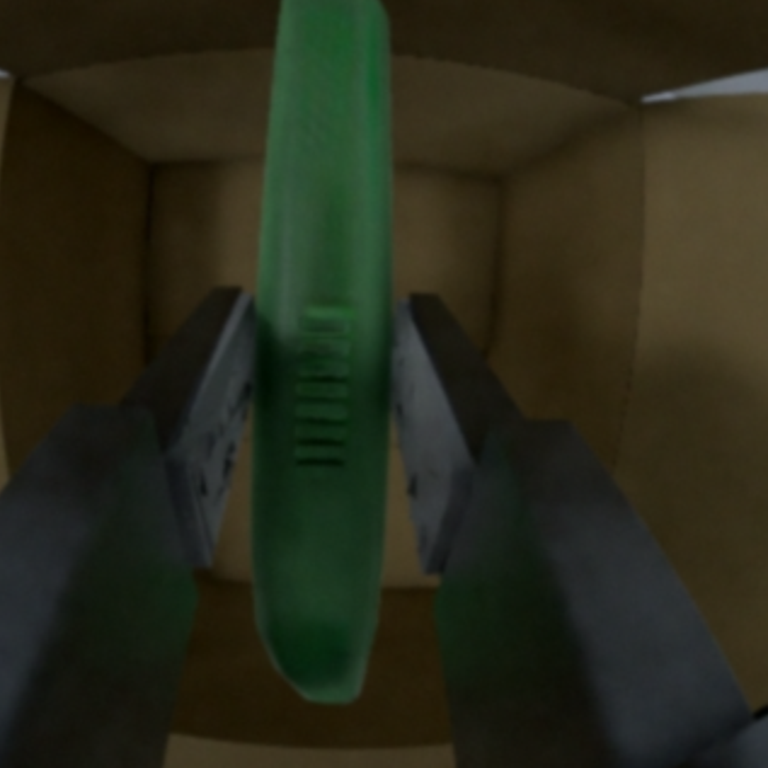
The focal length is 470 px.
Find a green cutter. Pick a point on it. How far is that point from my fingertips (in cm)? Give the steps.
Where the fingertips would meet: at (323, 338), depth ≈ 7.3 cm
Green cutter: at (328, 241), depth ≈ 6.2 cm
Forward = object depth − fingertip depth = 6.2 − 7.3 = -1.1 cm
Right of the fingertips ≈ 0.1 cm
Down from the fingertips ≈ -1.2 cm
Total distance = √(forward² + right² + down²) = √((-1.1)² + 0.1² + (-1.2)²) = 1.6 cm
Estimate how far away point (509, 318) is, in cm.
26.4
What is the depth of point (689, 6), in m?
0.05
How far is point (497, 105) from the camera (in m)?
0.16
